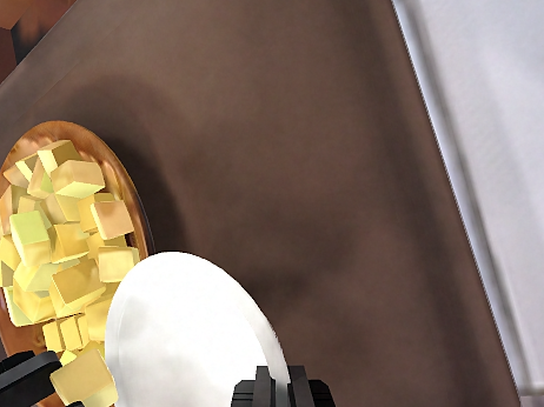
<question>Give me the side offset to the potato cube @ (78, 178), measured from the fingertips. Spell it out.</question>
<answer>left: one hundred seven millimetres</answer>
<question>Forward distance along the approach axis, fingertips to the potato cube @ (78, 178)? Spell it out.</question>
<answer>eighty-eight millimetres</answer>
